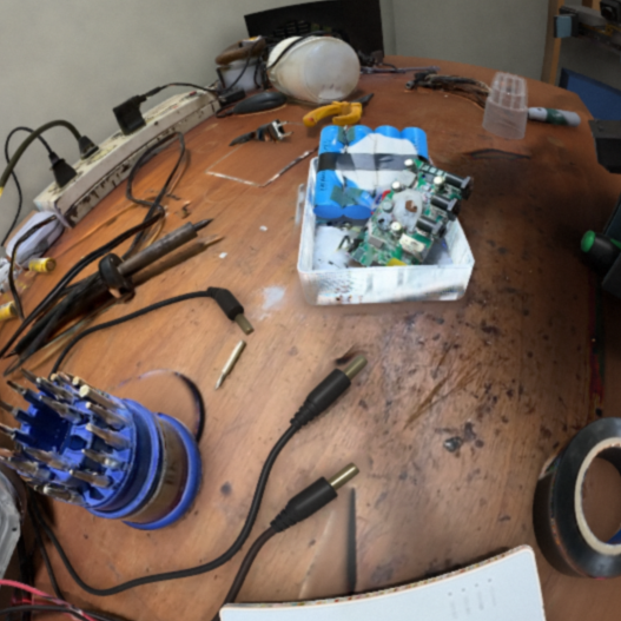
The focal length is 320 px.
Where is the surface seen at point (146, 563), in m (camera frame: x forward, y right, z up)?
(0.098, -0.073, -0.110)

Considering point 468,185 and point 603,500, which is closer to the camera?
point 603,500

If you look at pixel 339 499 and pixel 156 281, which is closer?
pixel 339 499

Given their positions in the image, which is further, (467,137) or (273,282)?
(467,137)

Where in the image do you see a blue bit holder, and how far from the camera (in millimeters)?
(99, 476), 73 millimeters

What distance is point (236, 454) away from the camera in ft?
0.416

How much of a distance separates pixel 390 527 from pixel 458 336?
0.091m

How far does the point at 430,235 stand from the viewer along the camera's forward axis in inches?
6.04

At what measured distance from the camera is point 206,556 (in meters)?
0.100

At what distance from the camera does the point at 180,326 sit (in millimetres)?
174

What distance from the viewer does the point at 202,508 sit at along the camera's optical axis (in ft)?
0.372

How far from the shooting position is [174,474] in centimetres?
10.5

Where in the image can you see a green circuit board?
[409,233]

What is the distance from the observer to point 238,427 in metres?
0.134

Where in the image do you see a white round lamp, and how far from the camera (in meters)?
[336, 61], 0.306 meters

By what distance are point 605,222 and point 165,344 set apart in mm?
327

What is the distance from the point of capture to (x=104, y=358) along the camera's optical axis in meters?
0.170

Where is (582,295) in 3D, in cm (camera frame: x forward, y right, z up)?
(14.3, 15.9, 1.1)

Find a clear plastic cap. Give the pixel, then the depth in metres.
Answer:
[504, 121], 0.249 metres

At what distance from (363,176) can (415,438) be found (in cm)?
14.9

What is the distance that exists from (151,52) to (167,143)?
0.234m
